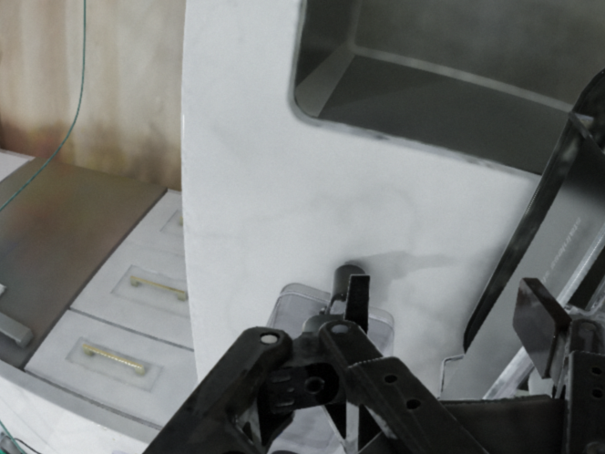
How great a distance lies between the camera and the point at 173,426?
80 mm

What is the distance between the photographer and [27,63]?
1405 millimetres

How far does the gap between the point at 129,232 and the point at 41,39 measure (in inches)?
32.36

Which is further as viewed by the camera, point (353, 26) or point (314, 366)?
point (353, 26)

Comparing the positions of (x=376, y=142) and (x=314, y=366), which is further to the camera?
(x=376, y=142)

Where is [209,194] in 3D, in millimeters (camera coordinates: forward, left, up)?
(370, 79, 27)

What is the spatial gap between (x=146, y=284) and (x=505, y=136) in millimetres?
932

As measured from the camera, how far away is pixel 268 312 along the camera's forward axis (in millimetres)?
433

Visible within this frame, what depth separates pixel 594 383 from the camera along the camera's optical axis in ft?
0.251

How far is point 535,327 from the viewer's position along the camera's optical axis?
132mm

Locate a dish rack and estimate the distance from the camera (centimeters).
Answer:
(573, 232), 19.4 centimeters

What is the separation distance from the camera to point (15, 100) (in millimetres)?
1512

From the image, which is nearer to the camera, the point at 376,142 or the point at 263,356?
the point at 263,356

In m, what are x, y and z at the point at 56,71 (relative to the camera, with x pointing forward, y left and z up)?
(1.398, 0.904, 0.551)

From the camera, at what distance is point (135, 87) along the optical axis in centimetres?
136.6

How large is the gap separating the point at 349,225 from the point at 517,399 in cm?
27.2

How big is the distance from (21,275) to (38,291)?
0.088 m

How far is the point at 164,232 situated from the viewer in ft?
4.082
